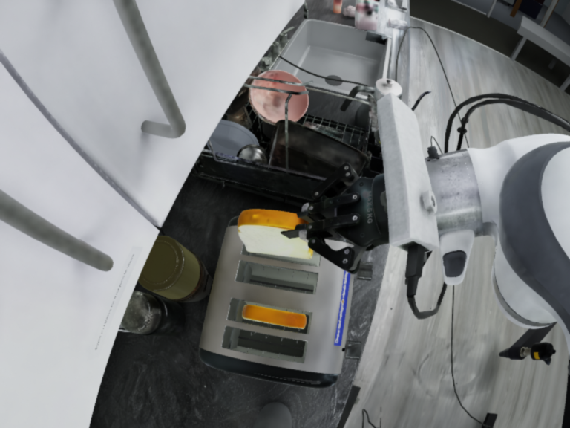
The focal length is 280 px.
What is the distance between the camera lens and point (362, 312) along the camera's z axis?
0.596 m

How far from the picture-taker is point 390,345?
51.92 inches

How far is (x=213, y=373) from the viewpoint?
1.790ft

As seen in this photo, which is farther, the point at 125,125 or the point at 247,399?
the point at 247,399

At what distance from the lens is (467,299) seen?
139.0cm

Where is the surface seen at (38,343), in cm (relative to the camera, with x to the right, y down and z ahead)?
(-12.9, 6.8, 9.4)

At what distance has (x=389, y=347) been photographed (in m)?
1.314

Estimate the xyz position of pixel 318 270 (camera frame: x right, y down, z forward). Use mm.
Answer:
(56, 94, 452)

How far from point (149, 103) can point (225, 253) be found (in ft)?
1.180

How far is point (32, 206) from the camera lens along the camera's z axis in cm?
8.6

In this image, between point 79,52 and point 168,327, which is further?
point 168,327

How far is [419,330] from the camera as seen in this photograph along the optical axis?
1340 mm

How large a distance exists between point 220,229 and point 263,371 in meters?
0.384

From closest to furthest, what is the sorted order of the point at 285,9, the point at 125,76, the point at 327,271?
1. the point at 125,76
2. the point at 285,9
3. the point at 327,271

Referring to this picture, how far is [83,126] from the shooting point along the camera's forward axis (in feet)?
0.339

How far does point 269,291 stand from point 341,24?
48.76 inches

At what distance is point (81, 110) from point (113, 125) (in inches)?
0.97
